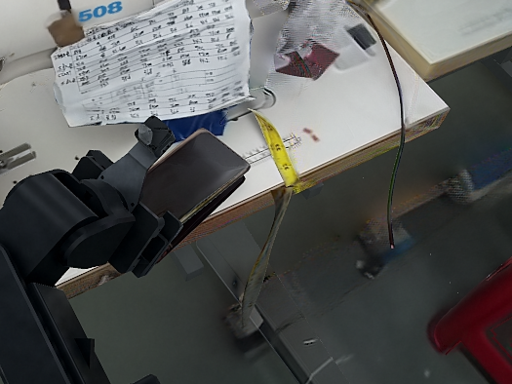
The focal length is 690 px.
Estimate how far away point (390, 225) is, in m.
0.908
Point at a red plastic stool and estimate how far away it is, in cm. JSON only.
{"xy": [477, 312], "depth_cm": 142.5}
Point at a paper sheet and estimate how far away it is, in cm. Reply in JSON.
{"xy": [173, 41], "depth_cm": 72.0}
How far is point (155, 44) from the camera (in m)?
0.711
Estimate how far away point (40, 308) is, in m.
0.529
